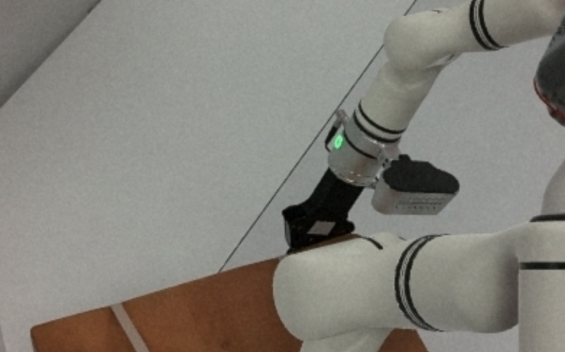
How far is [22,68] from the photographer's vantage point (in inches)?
91.90

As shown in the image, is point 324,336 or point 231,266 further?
point 231,266

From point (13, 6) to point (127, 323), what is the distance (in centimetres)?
61.3

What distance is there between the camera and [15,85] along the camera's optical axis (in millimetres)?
2333

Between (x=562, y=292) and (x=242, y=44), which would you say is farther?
(x=242, y=44)

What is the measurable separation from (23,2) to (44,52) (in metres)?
0.113

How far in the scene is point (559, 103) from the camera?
1.234 metres

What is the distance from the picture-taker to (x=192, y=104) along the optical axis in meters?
2.315

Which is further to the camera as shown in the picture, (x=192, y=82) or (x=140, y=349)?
(x=192, y=82)

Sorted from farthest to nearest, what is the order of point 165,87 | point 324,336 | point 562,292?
1. point 165,87
2. point 324,336
3. point 562,292

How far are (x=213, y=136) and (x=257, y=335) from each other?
48.9 centimetres

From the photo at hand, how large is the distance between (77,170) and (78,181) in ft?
0.061

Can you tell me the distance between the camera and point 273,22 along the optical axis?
2431 mm

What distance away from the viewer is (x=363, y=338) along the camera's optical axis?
135.7 centimetres

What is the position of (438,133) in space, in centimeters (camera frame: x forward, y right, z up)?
(226.8, 20.7, 5.6)

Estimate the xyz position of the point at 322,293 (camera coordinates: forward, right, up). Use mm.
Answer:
(1276, 30, -88)

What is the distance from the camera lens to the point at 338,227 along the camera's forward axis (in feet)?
6.300

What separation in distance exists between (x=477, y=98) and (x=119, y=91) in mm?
487

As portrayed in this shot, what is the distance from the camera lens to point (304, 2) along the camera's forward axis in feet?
8.073

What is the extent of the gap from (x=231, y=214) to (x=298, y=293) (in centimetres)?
88.5

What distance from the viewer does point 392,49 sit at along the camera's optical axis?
173.9 centimetres

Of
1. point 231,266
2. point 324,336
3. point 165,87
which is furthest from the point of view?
point 165,87

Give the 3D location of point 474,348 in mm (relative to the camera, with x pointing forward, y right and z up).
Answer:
(2015, 226, -203)
